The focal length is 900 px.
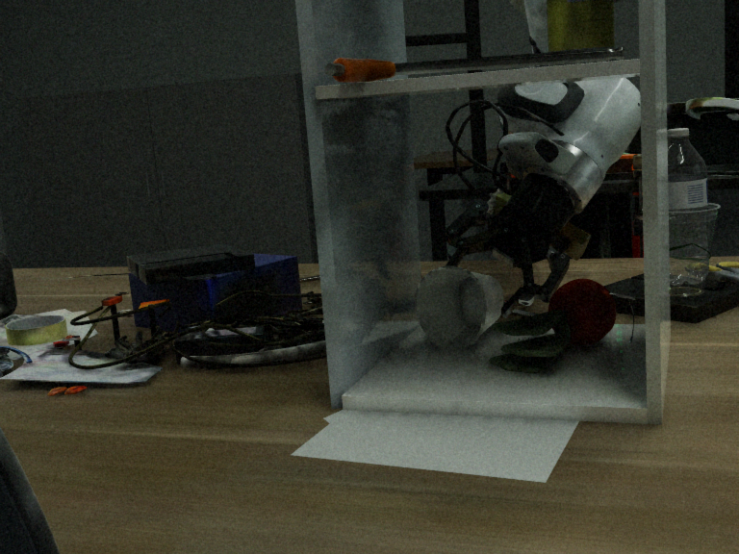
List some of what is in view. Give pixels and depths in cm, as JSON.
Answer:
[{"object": "white paper cup", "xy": [471, 299], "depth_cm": 111.4}, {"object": "small cable hank", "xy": [138, 349], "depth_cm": 107.6}]

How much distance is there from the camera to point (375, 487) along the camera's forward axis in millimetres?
702

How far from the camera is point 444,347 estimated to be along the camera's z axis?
1025mm

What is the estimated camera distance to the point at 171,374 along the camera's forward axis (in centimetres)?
105.9

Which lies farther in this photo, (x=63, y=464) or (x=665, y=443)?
(x=63, y=464)

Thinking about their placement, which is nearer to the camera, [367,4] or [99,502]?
[99,502]

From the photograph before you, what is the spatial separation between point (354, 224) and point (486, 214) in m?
0.258

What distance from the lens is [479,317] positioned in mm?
1110

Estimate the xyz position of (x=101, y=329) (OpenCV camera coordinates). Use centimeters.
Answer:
(-39.5, 7.7, 132.4)

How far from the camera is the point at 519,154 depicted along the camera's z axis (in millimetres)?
1097

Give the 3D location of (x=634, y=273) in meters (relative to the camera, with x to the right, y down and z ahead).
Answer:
(0.420, -0.005, 1.425)

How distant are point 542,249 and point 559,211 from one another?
0.052 m

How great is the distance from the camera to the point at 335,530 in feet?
2.085

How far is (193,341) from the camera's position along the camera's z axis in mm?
1087

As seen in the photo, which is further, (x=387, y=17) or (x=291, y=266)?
(x=291, y=266)

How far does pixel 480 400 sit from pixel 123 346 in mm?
506

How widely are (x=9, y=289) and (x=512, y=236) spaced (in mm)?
823

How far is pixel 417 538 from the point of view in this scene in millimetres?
615
